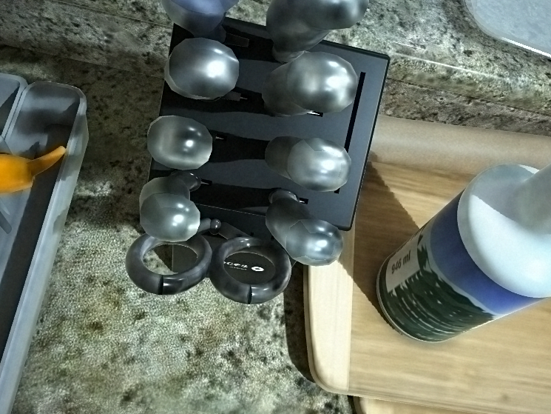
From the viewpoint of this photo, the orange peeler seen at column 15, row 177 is 0.335 meters away.
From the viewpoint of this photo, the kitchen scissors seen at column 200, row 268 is 0.255 meters away.
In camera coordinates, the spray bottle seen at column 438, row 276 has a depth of 0.335 meters.
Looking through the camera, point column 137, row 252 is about 0.264 meters away.
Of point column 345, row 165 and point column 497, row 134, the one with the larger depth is point column 497, row 134.
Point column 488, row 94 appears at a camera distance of 0.482 meters.
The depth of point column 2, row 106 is 0.418 meters.
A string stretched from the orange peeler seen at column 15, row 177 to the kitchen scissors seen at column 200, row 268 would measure 0.165 meters.
